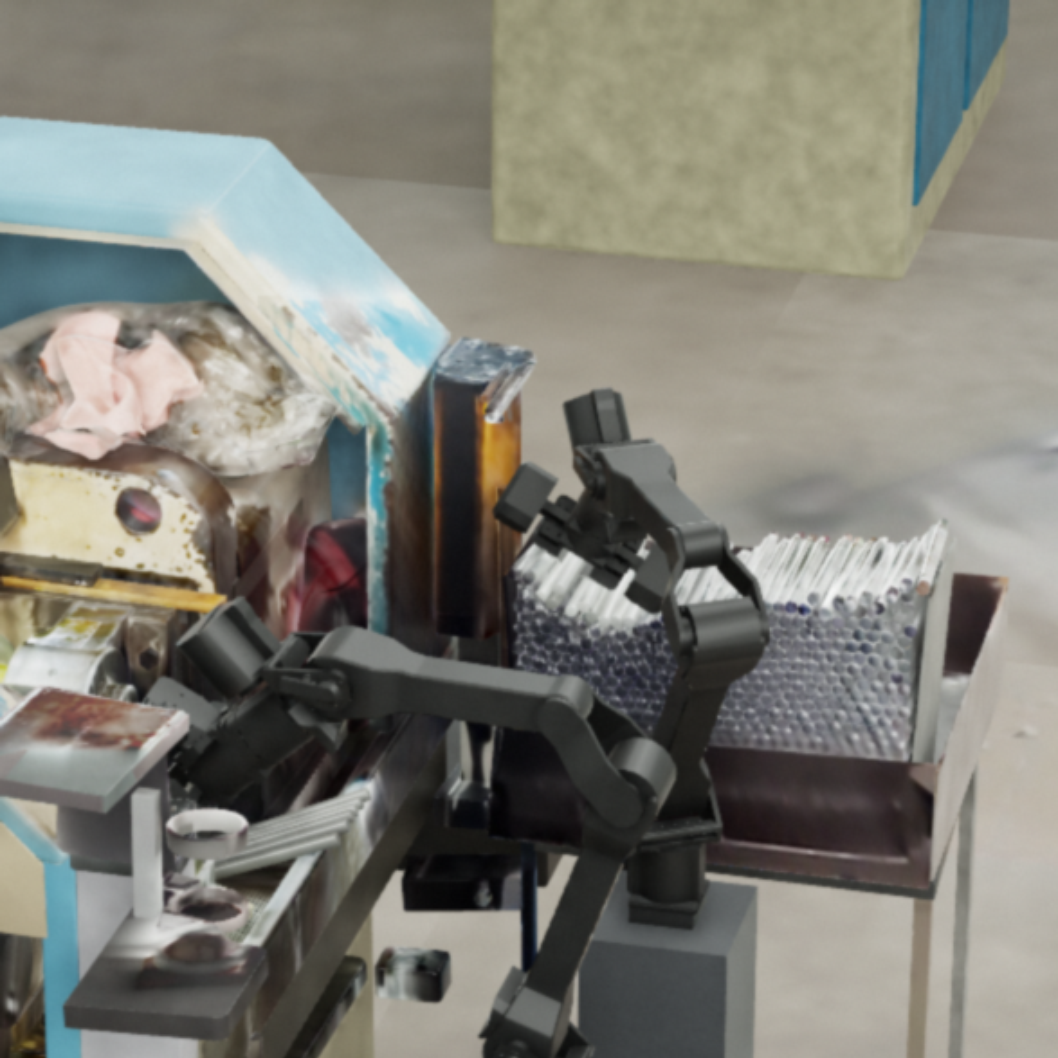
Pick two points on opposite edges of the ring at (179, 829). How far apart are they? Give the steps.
Actual span ≈ 6.1 cm
Opposite edges: (165, 834), (248, 834)
Span in the image = 248 - 165 = 83 px
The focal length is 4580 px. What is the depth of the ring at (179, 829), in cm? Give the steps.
Depth = focal length * actual span / span in the image = 4580 * 6.1 / 83 = 336.6 cm
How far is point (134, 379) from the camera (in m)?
4.281
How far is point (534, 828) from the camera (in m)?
4.501
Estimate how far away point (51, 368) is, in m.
4.307
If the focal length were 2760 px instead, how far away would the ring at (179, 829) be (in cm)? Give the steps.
Depth = focal length * actual span / span in the image = 2760 * 6.1 / 83 = 202.8 cm
